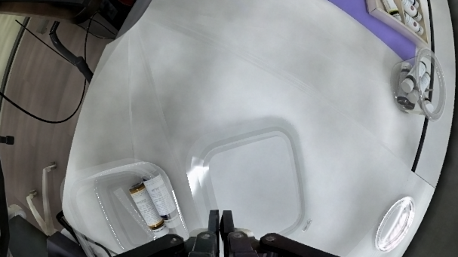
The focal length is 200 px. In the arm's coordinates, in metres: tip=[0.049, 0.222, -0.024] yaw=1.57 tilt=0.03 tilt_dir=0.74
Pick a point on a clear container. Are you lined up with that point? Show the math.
Clear container: at (411, 84)
Going straight down, the gripper lands at: (217, 191)
Gap right in the picture ≈ 0.302 m
Gap up in the picture ≈ 0.138 m
Picture right, in the arm's axes = (cos(yaw), sin(yaw)) = (cos(1.57), sin(1.57)) = (0.001, 1.000)
Picture up, in the arm's axes = (-sin(yaw), cos(yaw)) = (-1.000, 0.001)
Move = gap right × picture right + gap up × picture up = 0.302 × (0.001, 1.000) + 0.138 × (-1.000, 0.001) = (-0.138, 0.302) m
Goal = tip + move = (0.049, 0.222) + (-0.138, 0.302) = (-0.089, 0.524) m
Length of the move = √((-0.138)² + 0.302²) = 0.332 m
Lined up (within 0.02 m)? 0.332 ≥ 0.02, so no
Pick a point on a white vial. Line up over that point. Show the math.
White vial: at (138, 193)
Going straight down, the gripper lands at: (217, 191)
Gap right in the picture ≈ -0.099 m
Gap up in the picture ≈ -0.012 m
Picture right, in the arm's axes = (cos(yaw), sin(yaw)) = (cos(1.57), sin(1.57)) = (0.001, 1.000)
Picture up, in the arm's axes = (-sin(yaw), cos(yaw)) = (-1.000, 0.001)
Move = gap right × picture right + gap up × picture up = -0.099 × (0.001, 1.000) + (-0.012) × (-1.000, 0.001) = (0.012, -0.099) m
Goal = tip + move = (0.049, 0.222) + (0.012, -0.099) = (0.061, 0.123) m
Length of the move = √(0.012² + (-0.099)²) = 0.100 m
Already lined up (within 0.02 m)? 0.100 ≥ 0.02, so no
